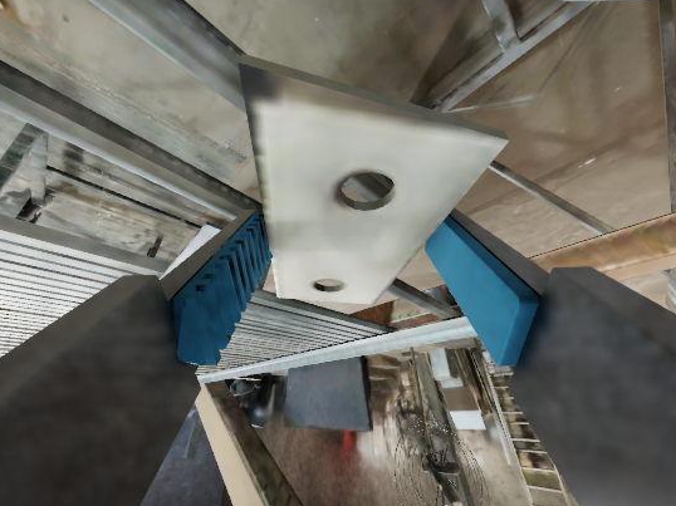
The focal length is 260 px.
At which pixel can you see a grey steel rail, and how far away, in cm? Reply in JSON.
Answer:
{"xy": [353, 349], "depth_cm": 42.1}

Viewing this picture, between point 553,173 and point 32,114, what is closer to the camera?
point 32,114

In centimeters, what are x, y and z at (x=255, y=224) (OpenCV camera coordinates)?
(-2.4, -0.8, 7.7)

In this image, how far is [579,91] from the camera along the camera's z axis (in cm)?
93.5

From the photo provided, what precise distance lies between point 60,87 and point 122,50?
1.015 feet

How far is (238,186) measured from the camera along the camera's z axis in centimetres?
131.7

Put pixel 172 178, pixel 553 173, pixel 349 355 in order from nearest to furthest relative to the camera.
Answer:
pixel 172 178 < pixel 349 355 < pixel 553 173

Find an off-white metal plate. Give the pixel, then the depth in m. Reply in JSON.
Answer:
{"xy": [321, 123], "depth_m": 0.049}

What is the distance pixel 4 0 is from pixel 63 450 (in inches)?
52.36

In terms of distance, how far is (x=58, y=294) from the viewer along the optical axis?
9.36 inches

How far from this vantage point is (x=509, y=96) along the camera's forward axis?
0.95 metres

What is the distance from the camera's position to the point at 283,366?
21.19 inches

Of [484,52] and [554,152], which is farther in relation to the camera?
[554,152]

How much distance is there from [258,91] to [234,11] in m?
0.99

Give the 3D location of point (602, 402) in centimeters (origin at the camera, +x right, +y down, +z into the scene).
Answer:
(3.2, 1.8, 3.2)

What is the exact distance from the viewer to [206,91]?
3.015 ft

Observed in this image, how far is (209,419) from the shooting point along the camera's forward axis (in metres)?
0.98

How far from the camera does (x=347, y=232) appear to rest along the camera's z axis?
3.13 inches
